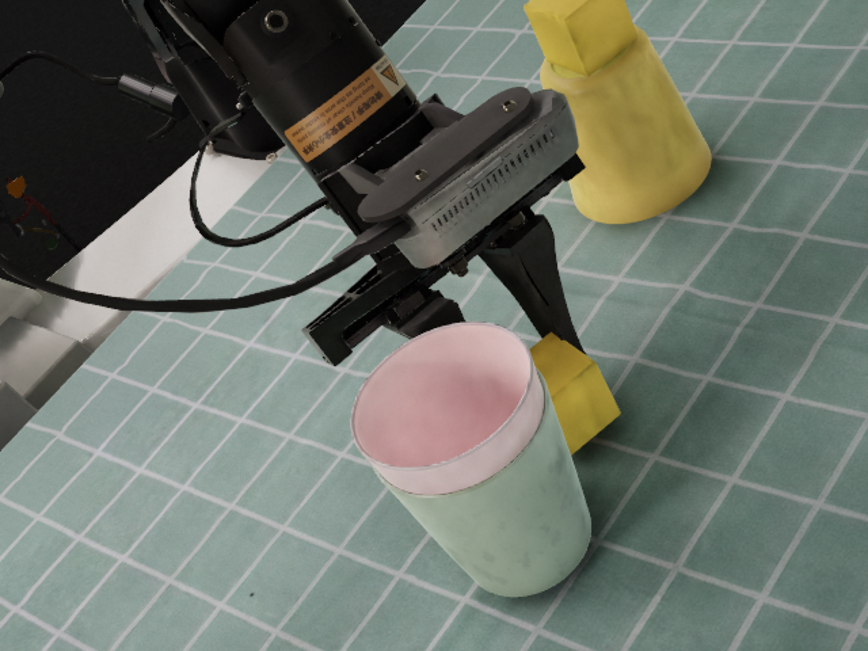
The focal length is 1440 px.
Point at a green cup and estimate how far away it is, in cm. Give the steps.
Pixel: (516, 525)
Endpoints: (437, 542), (572, 460)
Span in pixels = √((572 - 437)² + (542 - 460)²) = 158 px
Real span ≈ 6.3 cm
Distance from the camera = focal length × real span / span in pixels = 1440 × 6.3 / 158 = 57.4 cm
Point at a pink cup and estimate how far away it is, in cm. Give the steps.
Pixel: (423, 417)
Endpoints: (361, 452), (534, 366)
Span in pixels = √((534 - 361)² + (452 - 366)²) = 193 px
Real span ≈ 7.5 cm
Distance from the camera = focal length × real span / span in pixels = 1440 × 7.5 / 193 = 56.0 cm
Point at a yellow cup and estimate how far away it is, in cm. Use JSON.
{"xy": [642, 174], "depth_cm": 72.9}
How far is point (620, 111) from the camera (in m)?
0.710
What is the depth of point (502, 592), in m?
0.596
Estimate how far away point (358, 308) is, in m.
0.611
